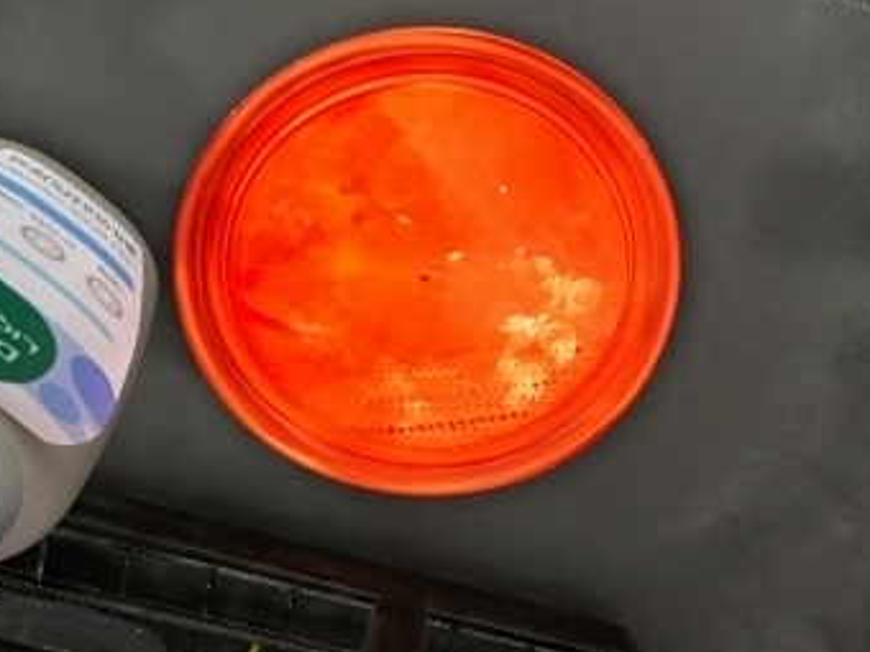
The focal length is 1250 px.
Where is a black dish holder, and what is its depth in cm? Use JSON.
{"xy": [203, 545], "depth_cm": 39.2}
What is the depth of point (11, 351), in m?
0.300
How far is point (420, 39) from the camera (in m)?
0.360
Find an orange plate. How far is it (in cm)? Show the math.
Pixel: (349, 228)
Endpoints: (174, 262), (680, 262)
Size in pixels = 680 - 174 = 506 px
Physical size ≈ 16.0 cm
Distance from the camera = focal length * physical size / size in pixels = 1250 * 16.0 / 506 = 39.5 cm
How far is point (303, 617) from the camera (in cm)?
44.2
